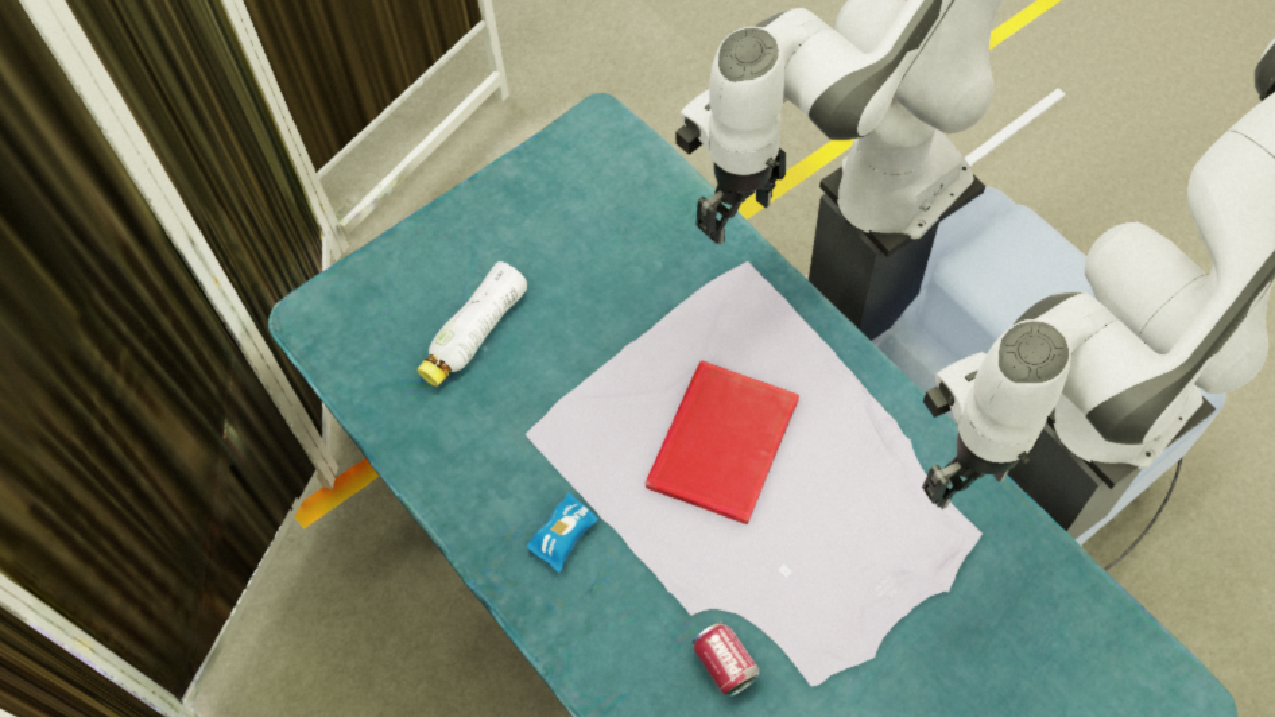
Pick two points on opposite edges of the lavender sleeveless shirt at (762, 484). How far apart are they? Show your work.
Physical size: about 58.6 cm
Edge pixels: (633, 342), (892, 627)
Size in pixels = sqrt((892 - 633)^2 + (627 - 342)^2) = 385 px
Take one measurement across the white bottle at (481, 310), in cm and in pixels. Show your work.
Physical size: about 19.6 cm
Edge pixels: (438, 366), (515, 269)
Size in pixels = sqrt((515 - 438)^2 + (366 - 269)^2) = 124 px
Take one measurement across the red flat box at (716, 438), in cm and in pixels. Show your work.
Physical size: about 16.3 cm
Edge pixels: (672, 420), (773, 462)
Size in pixels = sqrt((773 - 672)^2 + (462 - 420)^2) = 109 px
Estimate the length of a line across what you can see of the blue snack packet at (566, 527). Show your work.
Physical size: about 10.0 cm
Edge pixels: (542, 559), (583, 505)
Size in pixels = sqrt((583 - 542)^2 + (559 - 505)^2) = 68 px
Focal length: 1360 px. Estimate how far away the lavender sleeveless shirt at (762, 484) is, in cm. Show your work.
Depth = focal length * physical size / size in pixels = 1360 * 58.6 / 385 = 207.0 cm
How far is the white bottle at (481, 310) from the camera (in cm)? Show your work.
Depth = focal length * physical size / size in pixels = 1360 * 19.6 / 124 = 215.0 cm
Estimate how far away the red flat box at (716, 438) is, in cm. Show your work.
Depth = focal length * physical size / size in pixels = 1360 * 16.3 / 109 = 203.4 cm
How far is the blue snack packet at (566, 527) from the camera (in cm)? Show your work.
Depth = focal length * physical size / size in pixels = 1360 * 10.0 / 68 = 200.0 cm
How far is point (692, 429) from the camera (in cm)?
204.4
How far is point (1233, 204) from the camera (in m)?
1.39
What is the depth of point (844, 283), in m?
2.34
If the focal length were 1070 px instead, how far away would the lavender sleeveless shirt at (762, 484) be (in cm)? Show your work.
Depth = focal length * physical size / size in pixels = 1070 * 58.6 / 385 = 162.9 cm
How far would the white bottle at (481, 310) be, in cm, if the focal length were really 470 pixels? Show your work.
Depth = focal length * physical size / size in pixels = 470 * 19.6 / 124 = 74.3 cm
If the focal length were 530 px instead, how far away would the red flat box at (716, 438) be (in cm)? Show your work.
Depth = focal length * physical size / size in pixels = 530 * 16.3 / 109 = 79.3 cm
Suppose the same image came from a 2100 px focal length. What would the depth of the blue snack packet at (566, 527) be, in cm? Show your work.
Depth = focal length * physical size / size in pixels = 2100 * 10.0 / 68 = 308.8 cm
